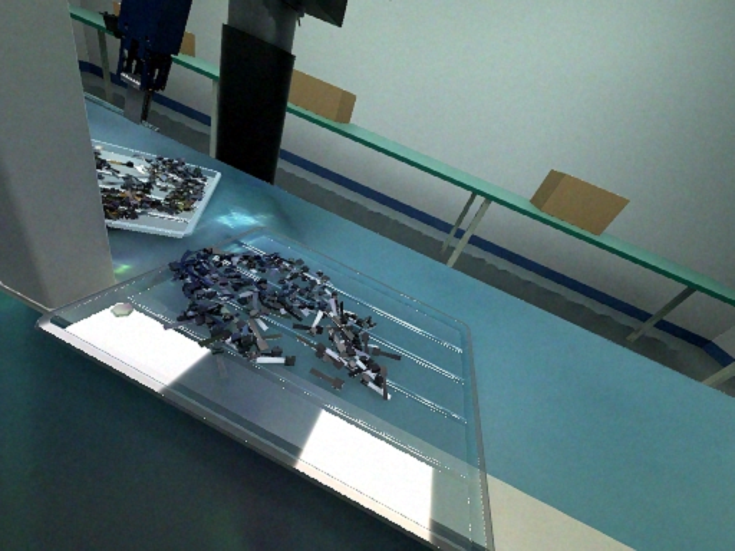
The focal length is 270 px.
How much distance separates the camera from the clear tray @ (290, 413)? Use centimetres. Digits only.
18.5
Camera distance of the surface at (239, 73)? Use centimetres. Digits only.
60.0
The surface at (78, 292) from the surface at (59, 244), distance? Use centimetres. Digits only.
4.2
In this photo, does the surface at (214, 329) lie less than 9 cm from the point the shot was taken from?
No.
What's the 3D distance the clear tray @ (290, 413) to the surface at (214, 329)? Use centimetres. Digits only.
8.7
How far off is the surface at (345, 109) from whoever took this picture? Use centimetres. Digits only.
206.0
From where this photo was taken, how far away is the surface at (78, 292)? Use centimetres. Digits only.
19.9
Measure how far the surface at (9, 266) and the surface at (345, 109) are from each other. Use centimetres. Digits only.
226.1
